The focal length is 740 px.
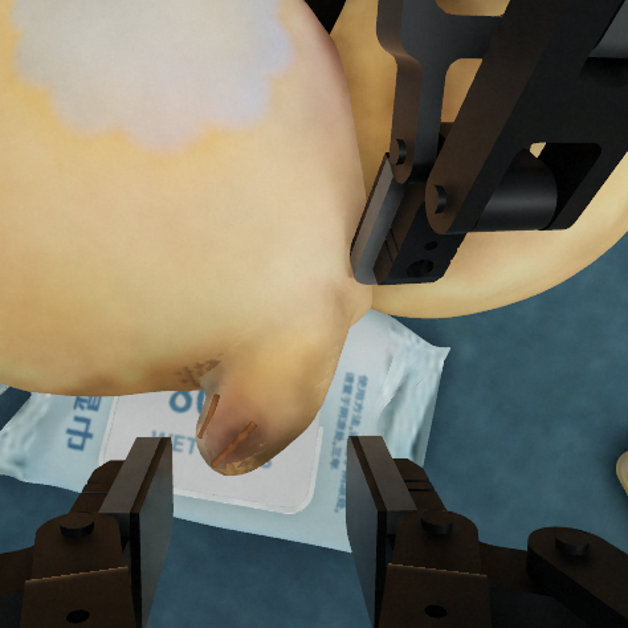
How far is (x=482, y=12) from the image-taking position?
0.16 m

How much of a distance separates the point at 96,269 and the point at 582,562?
10.6 centimetres

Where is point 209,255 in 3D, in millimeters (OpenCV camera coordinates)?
(-22, -13, 157)

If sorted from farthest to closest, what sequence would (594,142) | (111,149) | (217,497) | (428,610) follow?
(217,497) → (111,149) → (594,142) → (428,610)

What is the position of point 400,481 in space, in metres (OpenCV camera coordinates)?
(0.015, 0.029, 0.133)

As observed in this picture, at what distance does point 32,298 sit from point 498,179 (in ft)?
0.33

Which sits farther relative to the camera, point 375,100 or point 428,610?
point 375,100

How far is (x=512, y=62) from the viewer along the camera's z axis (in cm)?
10.4

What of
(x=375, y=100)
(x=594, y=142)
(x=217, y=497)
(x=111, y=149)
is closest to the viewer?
(x=594, y=142)

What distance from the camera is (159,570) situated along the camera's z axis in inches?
5.55

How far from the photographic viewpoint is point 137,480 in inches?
5.16

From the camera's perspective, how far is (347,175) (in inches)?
6.79

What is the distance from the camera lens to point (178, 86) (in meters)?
0.15

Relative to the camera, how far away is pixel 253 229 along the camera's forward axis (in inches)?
6.24

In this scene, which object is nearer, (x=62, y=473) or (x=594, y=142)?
(x=594, y=142)

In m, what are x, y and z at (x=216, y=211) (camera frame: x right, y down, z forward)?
(-0.020, -0.022, 0.155)

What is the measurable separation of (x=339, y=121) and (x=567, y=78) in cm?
7.8

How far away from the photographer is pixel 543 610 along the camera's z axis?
107 millimetres

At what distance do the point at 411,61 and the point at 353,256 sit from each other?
54 millimetres

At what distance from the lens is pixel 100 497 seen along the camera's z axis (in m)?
0.13

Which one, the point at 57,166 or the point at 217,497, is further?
the point at 217,497

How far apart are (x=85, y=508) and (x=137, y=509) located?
1.4 cm

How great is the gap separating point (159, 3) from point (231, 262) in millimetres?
59
